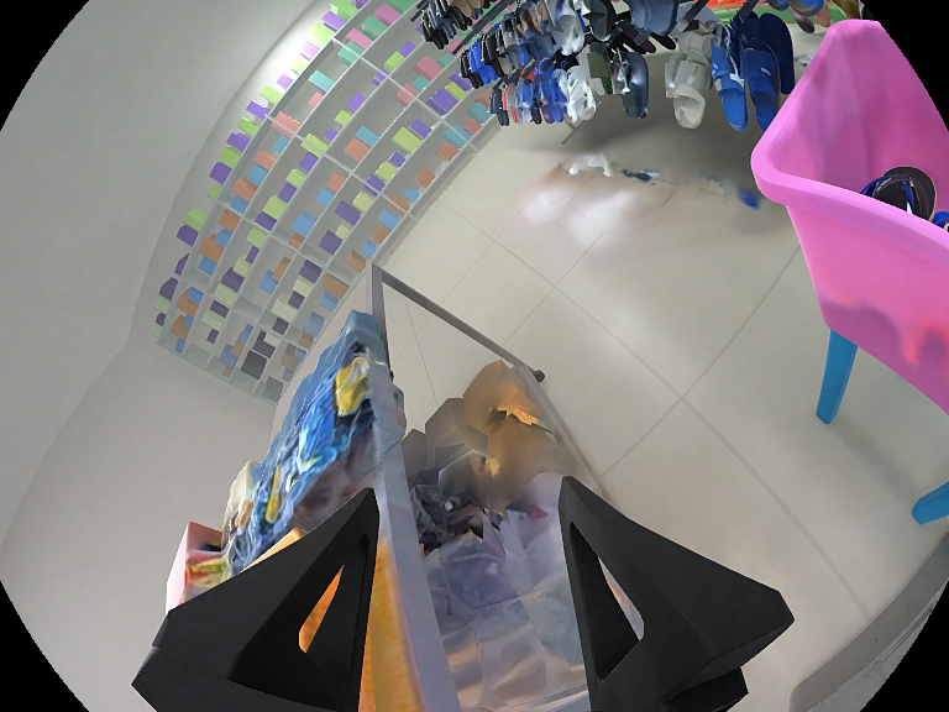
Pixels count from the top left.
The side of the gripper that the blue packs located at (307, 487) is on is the left.
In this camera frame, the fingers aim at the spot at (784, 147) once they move up.
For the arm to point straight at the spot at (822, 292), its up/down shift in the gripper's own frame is 2 inches up.
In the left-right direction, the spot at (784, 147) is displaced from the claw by 12 inches to the right.
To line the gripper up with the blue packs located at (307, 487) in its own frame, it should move 8 inches to the left and 8 inches down.
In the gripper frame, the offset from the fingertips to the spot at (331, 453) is 6 inches to the left, 7 inches down and 9 inches forward.
